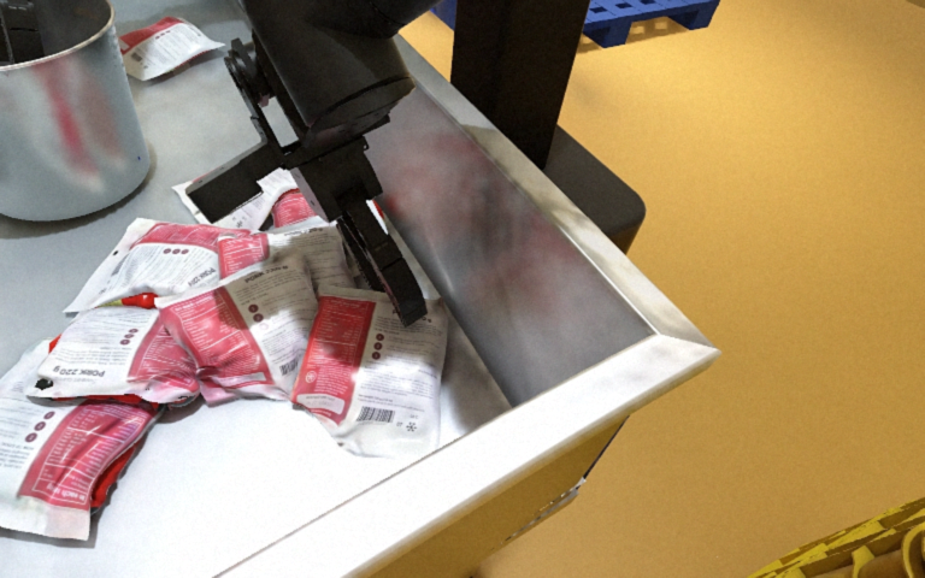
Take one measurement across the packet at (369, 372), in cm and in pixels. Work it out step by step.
Real size ≈ 17.1 cm
Edges: (360, 457), (379, 291)
Size in the image = sqrt((379 - 360)^2 + (457 - 291)^2) = 167 px
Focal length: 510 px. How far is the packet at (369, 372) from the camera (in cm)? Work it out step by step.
Distance = focal length * real size / size in the image = 510 * 17.1 / 167 = 52.2 cm
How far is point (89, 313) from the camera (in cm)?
49.9
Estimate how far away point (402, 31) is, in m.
2.153
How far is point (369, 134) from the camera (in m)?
0.594
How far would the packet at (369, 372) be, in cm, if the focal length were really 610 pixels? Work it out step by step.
Distance = focal length * real size / size in the image = 610 * 17.1 / 167 = 62.5 cm
